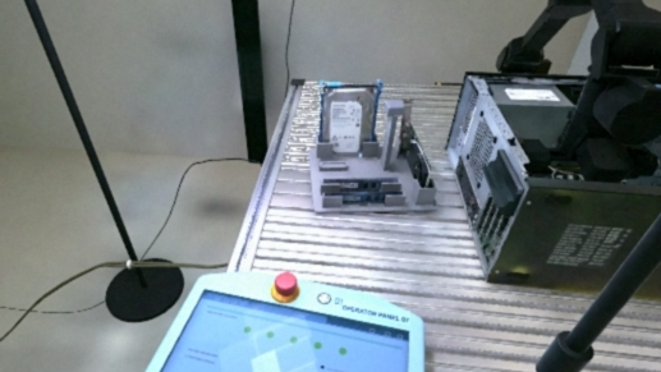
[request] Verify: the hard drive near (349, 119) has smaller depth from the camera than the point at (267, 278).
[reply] no
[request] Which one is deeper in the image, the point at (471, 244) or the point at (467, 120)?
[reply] the point at (467, 120)
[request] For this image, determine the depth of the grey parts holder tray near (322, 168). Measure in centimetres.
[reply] approximately 76.1 centimeters
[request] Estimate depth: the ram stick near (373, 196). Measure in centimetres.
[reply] approximately 67.8 centimeters
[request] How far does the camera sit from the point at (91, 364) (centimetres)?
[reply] approximately 121.1 centimeters
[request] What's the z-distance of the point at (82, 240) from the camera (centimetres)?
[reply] approximately 164.6 centimeters
